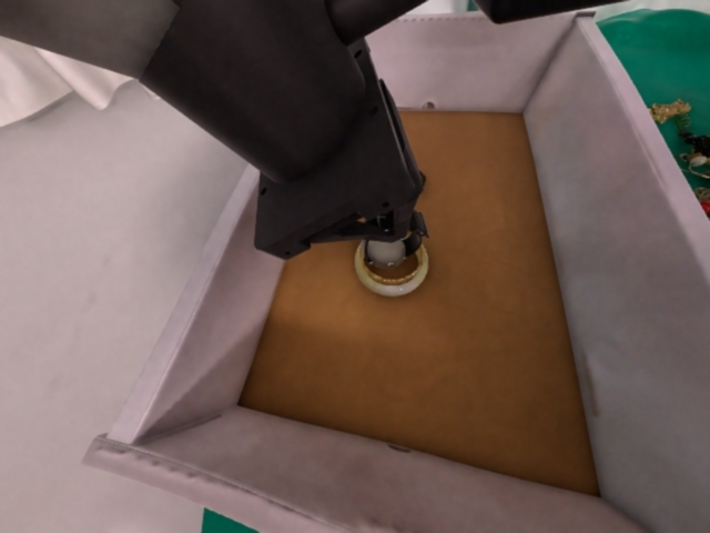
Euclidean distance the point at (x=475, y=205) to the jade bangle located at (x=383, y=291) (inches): 6.6
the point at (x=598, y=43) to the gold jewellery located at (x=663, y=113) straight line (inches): 8.3
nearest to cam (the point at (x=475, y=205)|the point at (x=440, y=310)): point at (x=440, y=310)
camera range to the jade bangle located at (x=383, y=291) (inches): 8.6
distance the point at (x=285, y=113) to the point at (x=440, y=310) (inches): 8.3
